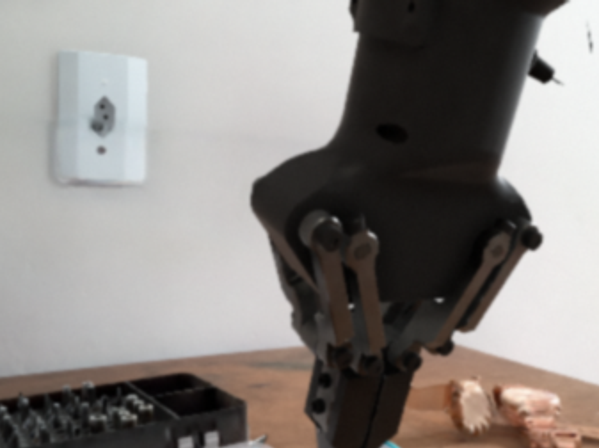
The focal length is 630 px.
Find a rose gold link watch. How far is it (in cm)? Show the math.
Location: (507, 400)
Opposite edges: (522, 435), (559, 401)
Size in the image = √((559 - 522)² + (435 - 401)²) = 50 px
True size ≈ 3.5 cm
Depth = focal length × true size / size in the image = 630 × 3.5 / 50 = 44.1 cm
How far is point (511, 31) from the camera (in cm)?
15.9
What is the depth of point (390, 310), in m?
0.220
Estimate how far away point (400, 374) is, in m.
0.212
